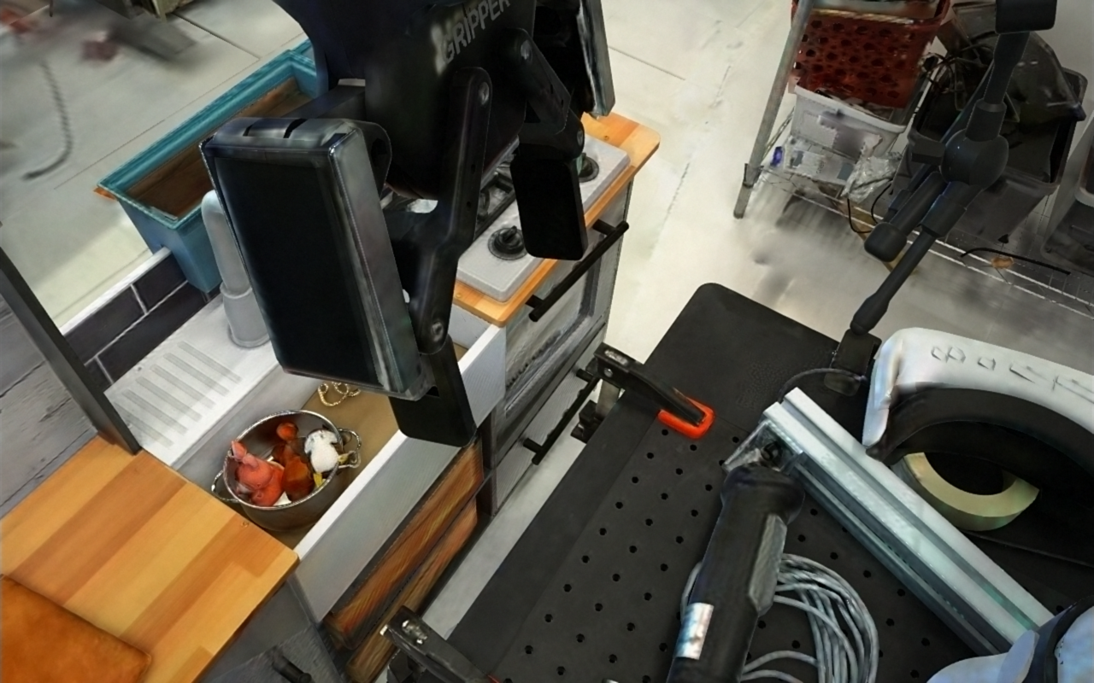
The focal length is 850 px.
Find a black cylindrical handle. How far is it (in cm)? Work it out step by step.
Pixel: (750, 496)
Endpoints: (699, 569), (775, 592)
Size in the image = √((775 - 699)² + (592 - 569)²) = 79 px
Actual size ≈ 5.0 cm
Depth = focal length · actual size / size in the image = 850 · 5.0 / 79 = 53.8 cm
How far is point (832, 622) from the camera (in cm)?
57.0
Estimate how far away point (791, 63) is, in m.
1.563
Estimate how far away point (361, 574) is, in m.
1.119
